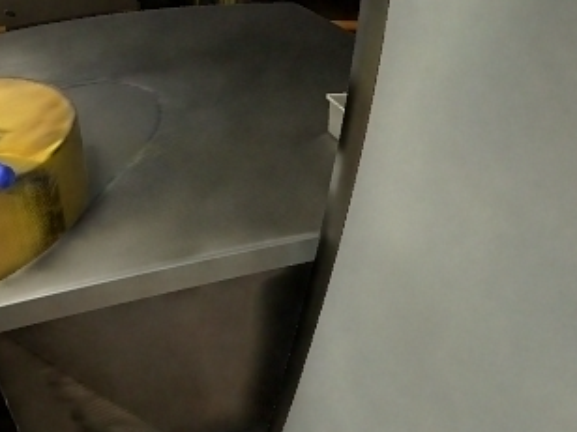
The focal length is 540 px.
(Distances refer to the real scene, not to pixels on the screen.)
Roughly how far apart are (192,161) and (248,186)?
108mm

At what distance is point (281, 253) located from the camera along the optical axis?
0.73 m

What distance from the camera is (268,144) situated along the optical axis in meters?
0.93

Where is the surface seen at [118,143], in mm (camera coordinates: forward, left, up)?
(883, 281, 130)

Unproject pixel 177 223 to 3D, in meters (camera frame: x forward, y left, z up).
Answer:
(0.720, 0.151, -0.010)

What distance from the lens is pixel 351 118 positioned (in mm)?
629

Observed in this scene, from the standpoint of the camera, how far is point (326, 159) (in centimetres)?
92.0

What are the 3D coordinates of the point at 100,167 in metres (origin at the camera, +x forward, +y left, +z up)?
(0.815, 0.292, 0.083)

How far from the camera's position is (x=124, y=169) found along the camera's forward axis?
0.82 m

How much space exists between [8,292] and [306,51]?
3.419ft

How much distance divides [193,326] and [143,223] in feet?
0.72

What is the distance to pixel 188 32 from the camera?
1424 millimetres

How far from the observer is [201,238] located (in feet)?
2.30

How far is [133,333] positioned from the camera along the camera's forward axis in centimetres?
79.0

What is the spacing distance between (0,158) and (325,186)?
48.0 centimetres

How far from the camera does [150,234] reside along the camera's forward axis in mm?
693

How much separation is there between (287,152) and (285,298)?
247 millimetres
